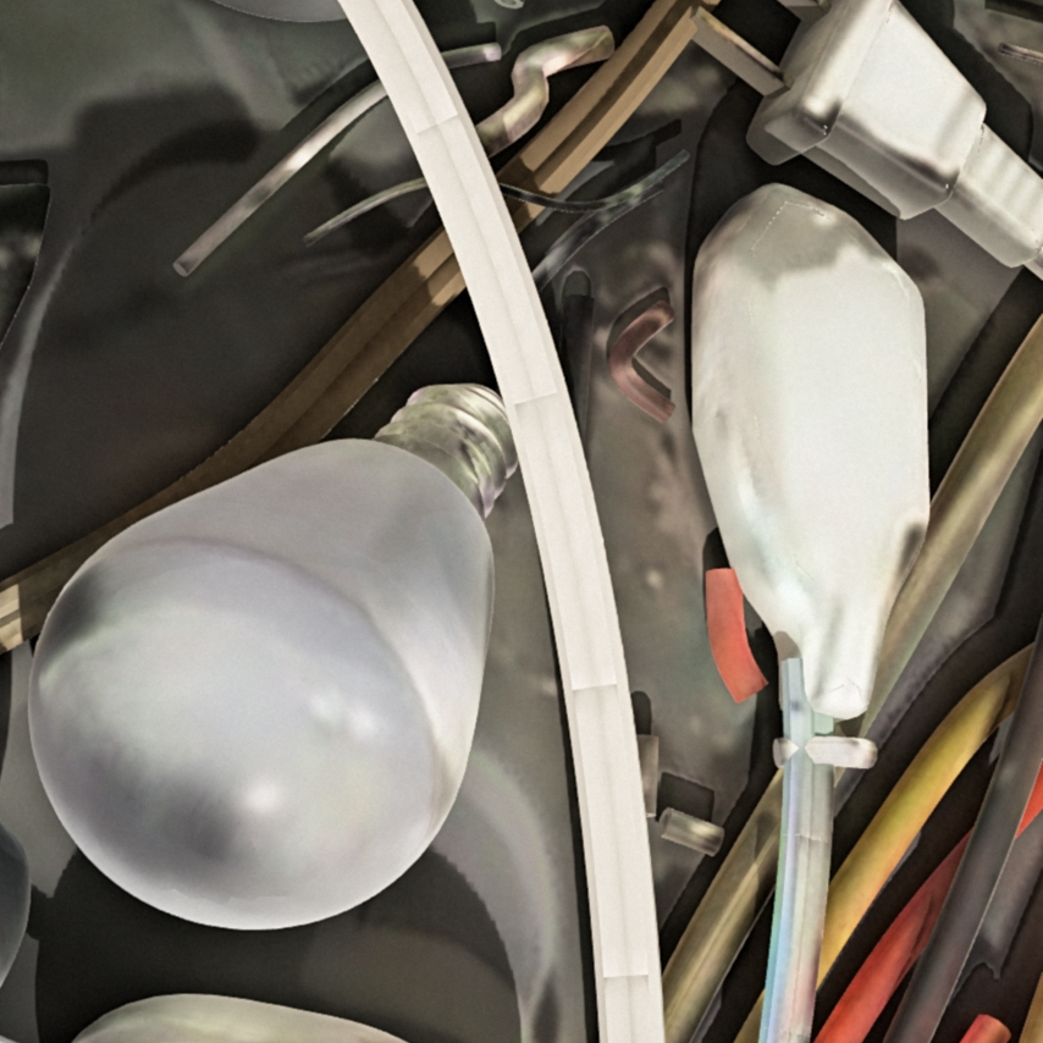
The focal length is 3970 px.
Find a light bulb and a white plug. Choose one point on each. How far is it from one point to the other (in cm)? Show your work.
Light bulb: at (298, 586), depth ~ 45.9 cm
White plug: at (926, 128), depth ~ 53.6 cm
Gap across the image ~ 10.3 cm
Depth gap = 53.6 - 45.9 = 7.7 cm
Total distance = sqrt(gap across the image**2 + depth gap**2) = sqrt(10.3**2 + 7.7**2) = 12.9 cm
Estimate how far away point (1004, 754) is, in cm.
53.0
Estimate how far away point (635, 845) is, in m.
0.501
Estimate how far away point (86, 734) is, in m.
0.461
